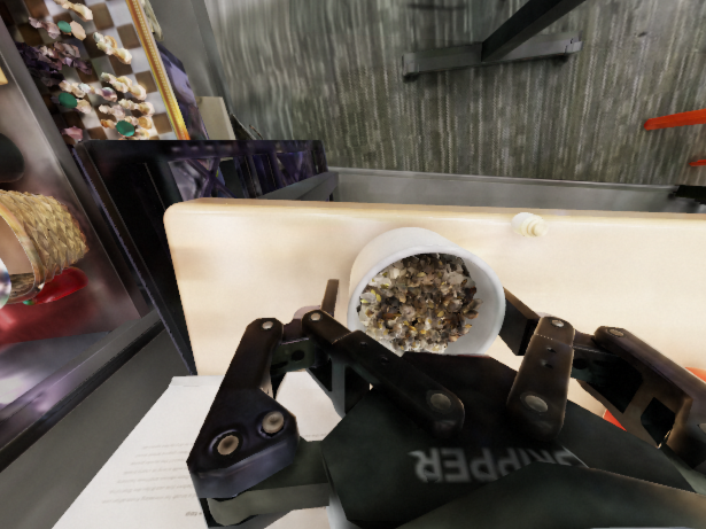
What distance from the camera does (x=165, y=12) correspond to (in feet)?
2.686

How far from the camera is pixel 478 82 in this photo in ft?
3.178

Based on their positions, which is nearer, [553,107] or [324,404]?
[324,404]

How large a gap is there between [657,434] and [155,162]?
59.0 centimetres

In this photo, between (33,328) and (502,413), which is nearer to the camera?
(502,413)

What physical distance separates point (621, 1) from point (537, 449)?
150.8 cm

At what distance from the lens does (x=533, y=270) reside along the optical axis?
18.5cm

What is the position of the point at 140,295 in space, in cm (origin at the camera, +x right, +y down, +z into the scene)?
(-40.9, 5.9, 50.4)

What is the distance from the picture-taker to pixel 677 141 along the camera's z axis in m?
1.026

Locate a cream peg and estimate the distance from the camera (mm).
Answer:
(541, 227), 153 mm

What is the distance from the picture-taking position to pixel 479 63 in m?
0.930

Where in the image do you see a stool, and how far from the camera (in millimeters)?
(681,118), 898 millimeters

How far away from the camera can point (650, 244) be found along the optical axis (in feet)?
0.582

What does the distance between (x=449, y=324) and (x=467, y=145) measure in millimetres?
1109

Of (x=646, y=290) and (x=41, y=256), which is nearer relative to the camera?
(x=646, y=290)

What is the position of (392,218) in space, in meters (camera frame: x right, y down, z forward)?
(0.026, -0.030, 0.172)

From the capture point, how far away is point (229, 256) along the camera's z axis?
0.597ft

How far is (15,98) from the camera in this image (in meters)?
0.363

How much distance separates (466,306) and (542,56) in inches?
49.64
